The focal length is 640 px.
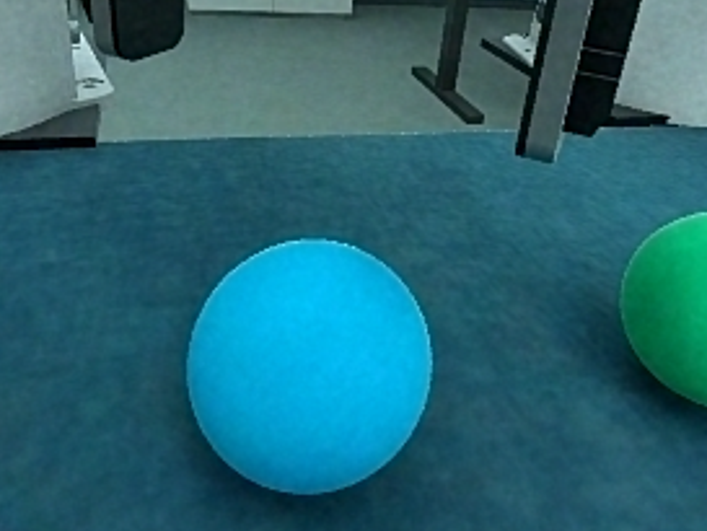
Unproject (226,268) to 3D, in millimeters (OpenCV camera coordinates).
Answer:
(-49, -2, 260)

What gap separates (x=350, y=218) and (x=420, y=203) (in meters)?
0.040

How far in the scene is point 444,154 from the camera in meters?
0.367

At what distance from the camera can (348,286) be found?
0.154 metres

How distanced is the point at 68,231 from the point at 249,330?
0.157 m

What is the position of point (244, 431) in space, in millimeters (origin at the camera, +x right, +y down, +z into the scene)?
(-23, 35, 151)

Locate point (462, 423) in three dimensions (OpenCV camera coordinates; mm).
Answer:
(34, 46, 205)

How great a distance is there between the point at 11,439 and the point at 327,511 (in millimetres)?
88

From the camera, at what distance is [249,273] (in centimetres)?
16.1

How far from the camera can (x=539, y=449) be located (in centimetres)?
19.9

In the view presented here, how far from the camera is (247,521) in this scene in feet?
0.572

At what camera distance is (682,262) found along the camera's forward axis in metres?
0.195

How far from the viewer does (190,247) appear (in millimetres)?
270

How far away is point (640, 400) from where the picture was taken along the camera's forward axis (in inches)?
8.61

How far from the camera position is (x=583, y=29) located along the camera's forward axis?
9.3cm
